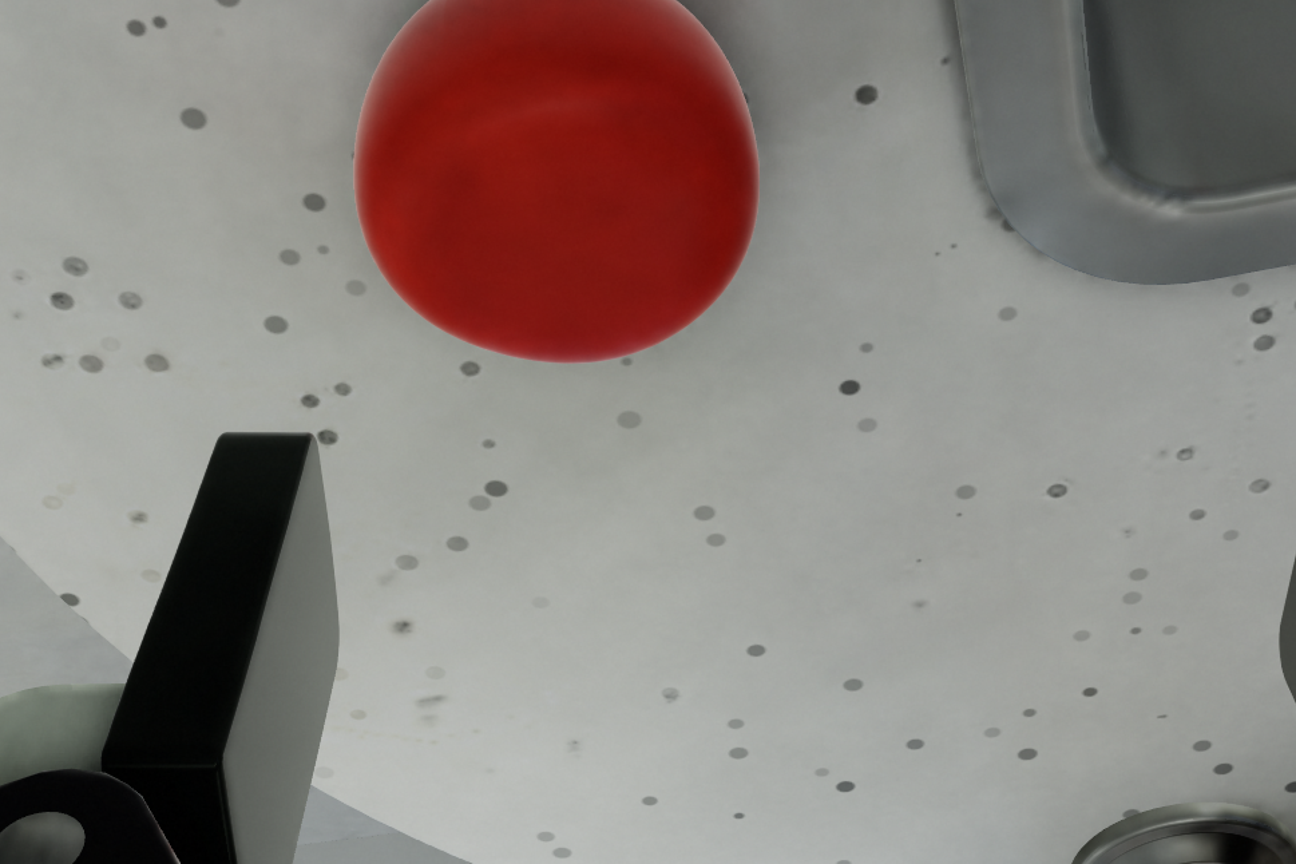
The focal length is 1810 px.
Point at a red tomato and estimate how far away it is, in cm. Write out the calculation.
Position in the image: (510, 100)
Edge pixels: (353, 158), (758, 158)
Size in pixels = 758 − 353 = 405 px
Actual size ≈ 4.5 cm
Depth = focal length × actual size / size in pixels = 1810 × 4.5 / 405 = 20.1 cm
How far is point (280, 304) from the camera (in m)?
0.26
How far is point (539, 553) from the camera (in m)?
0.29
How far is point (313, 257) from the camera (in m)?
0.25
